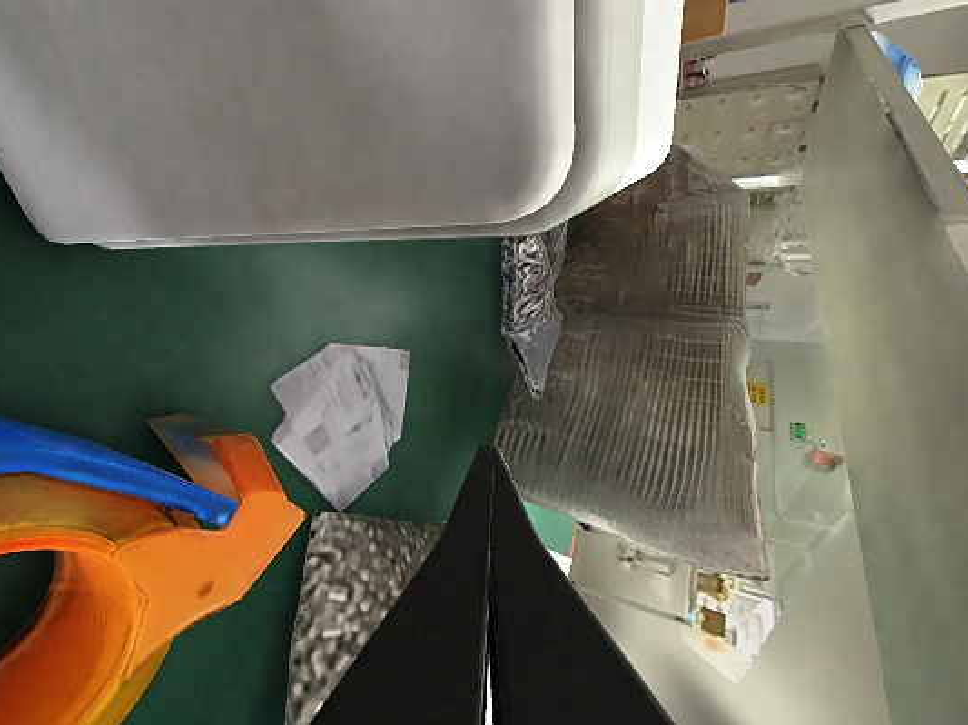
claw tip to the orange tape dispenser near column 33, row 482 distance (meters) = 0.13
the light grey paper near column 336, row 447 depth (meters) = 0.28
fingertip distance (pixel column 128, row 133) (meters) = 0.11
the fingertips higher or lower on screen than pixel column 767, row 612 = higher
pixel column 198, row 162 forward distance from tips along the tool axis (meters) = 0.03
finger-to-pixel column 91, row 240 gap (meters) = 0.14
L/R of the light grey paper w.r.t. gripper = left
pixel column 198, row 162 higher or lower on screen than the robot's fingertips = higher
